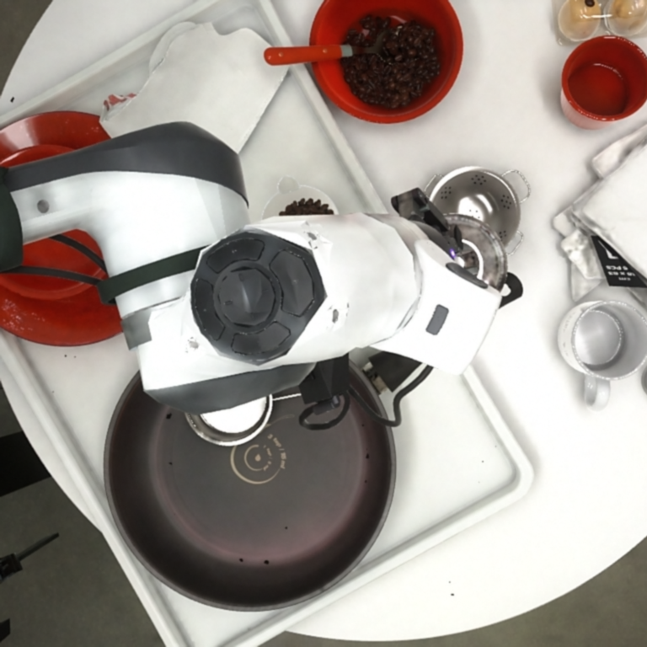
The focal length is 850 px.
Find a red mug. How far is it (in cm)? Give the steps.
Position in the image: (589, 80)
Edges: (564, 114), (641, 50)
Span in the image = sqrt((641 - 564)^2 + (114 - 50)^2) = 100 px
Physical span ≈ 10.6 cm
Depth = focal length * physical span / span in the image = 850 * 10.6 / 100 = 90.1 cm
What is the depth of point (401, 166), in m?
0.960
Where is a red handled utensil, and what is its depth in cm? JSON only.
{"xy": [314, 54], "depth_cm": 88.8}
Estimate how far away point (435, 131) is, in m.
0.959
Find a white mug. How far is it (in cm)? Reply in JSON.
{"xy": [605, 325], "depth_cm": 95.6}
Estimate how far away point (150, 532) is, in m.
0.934
